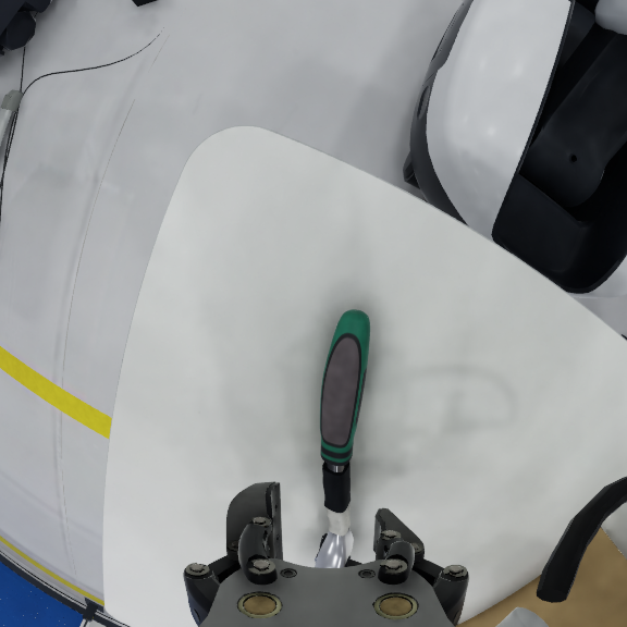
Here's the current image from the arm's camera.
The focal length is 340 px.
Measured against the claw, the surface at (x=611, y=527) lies right.
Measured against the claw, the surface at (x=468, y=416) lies right.
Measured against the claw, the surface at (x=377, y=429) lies right.
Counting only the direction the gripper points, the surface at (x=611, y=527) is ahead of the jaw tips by ten centimetres.
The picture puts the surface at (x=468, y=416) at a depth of twenty centimetres.
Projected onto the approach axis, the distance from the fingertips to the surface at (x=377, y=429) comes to two centimetres.
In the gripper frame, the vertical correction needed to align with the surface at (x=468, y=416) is five centimetres up.
